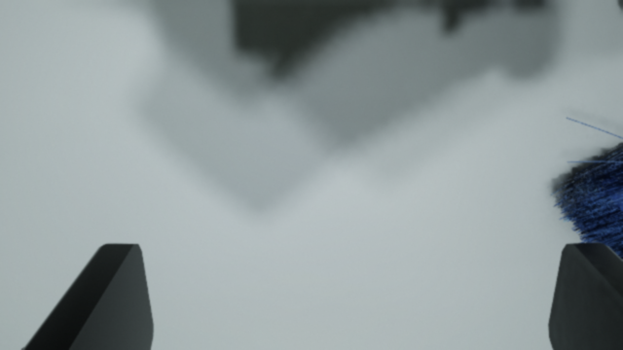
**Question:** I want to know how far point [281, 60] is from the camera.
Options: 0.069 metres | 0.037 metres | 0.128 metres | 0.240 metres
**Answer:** 0.240 metres

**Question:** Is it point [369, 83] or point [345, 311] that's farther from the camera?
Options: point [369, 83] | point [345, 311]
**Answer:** point [345, 311]

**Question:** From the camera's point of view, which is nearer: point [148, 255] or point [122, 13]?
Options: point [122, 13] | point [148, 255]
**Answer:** point [122, 13]

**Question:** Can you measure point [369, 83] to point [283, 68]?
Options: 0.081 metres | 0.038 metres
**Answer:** 0.038 metres

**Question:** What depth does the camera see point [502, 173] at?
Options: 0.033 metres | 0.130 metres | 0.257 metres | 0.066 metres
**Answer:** 0.257 metres

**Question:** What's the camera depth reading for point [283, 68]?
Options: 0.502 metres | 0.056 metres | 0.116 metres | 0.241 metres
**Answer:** 0.241 metres

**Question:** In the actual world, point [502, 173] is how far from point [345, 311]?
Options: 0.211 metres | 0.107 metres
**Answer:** 0.107 metres

